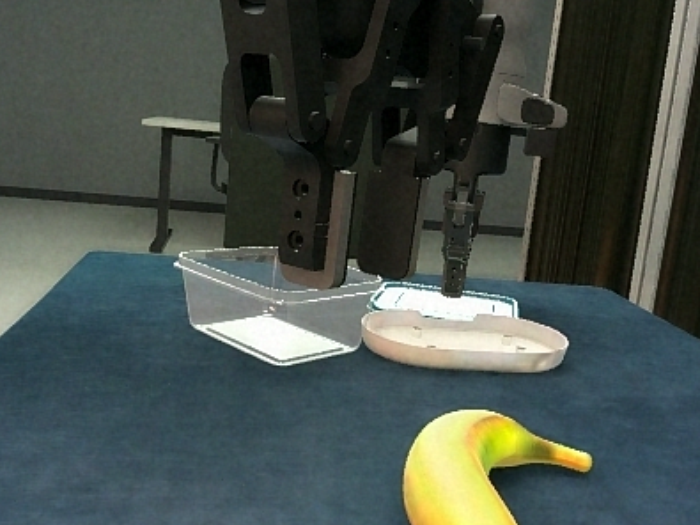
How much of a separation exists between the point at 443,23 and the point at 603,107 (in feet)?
3.299

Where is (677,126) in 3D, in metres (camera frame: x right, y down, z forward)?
(0.404, -0.167, 0.933)

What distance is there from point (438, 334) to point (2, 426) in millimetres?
348

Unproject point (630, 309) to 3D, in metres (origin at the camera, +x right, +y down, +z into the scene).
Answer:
(0.299, 0.050, 0.812)

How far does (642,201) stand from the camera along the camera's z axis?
99.5 centimetres

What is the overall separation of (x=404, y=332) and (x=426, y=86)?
394mm

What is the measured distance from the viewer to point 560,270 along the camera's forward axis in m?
1.323

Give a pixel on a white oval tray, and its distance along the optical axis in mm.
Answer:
(486,341), 633 mm

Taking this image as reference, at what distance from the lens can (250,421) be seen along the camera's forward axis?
1.433ft

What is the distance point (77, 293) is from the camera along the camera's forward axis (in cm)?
66.5

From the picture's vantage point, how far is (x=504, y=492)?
381mm

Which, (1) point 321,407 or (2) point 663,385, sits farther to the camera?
(2) point 663,385

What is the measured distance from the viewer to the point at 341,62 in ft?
0.754

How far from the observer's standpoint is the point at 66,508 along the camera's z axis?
331mm

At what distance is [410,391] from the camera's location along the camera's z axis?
20.00 inches

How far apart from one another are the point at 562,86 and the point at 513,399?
1033 millimetres

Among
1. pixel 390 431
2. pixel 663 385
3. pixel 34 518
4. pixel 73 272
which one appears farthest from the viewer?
pixel 73 272

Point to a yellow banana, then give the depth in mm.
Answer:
[442,499], 297 mm

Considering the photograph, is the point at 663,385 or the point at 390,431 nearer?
the point at 390,431
